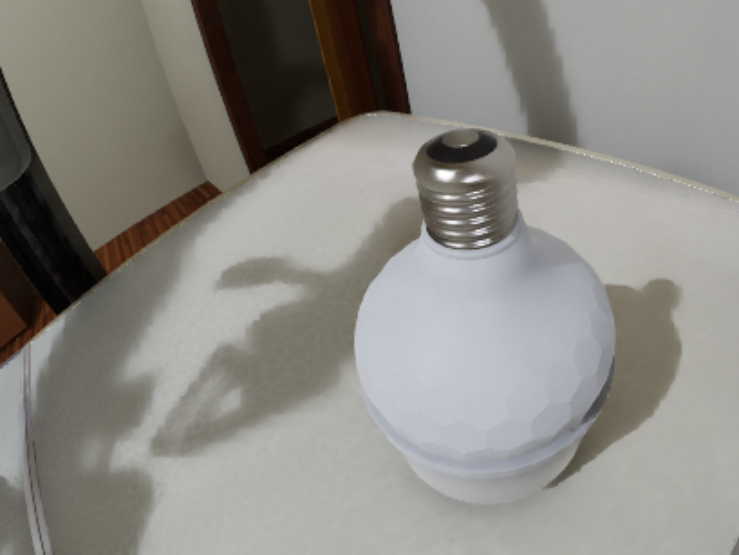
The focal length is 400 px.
**Question:** The white bulb at (479, 315) is how far from the camera, in mm?
**Answer:** 103 millimeters

**Question:** Along the viewing direction, how far away is the point at (87, 472), in mm?
**Answer:** 231 millimeters

**Question:** Farther one, the point at (172, 516) or the point at (436, 302)?
**Answer:** the point at (172, 516)

**Question:** Tell me the distance between the camera and the point at (532, 409). Report lengths in mm.
**Answer:** 99 millimeters

**Question:** Is the camera more than 100 millimeters away from the point at (571, 0)?
**Answer:** yes

**Question:** What is the depth value of the point at (434, 75), in mm?
**Answer:** 525 millimeters

**Question:** Depth estimate for the point at (551, 449), please. Report lengths in mm.
**Answer:** 111 millimeters

